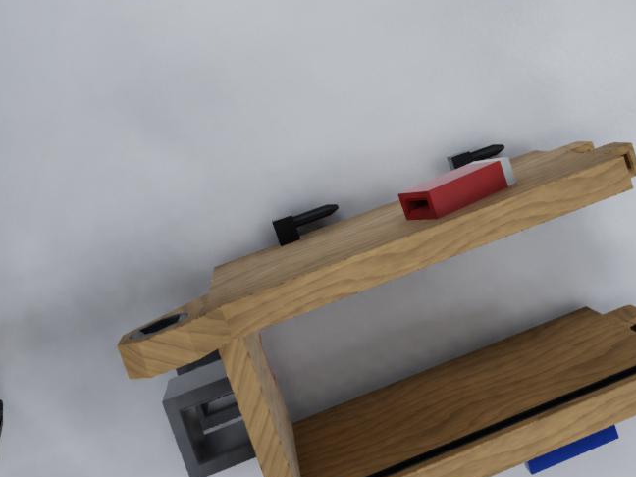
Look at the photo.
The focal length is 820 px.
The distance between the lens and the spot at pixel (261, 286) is 255 mm.
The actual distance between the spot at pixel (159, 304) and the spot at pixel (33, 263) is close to 49 mm.
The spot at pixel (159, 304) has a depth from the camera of 327 mm.
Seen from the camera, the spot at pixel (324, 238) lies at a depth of 299 mm.
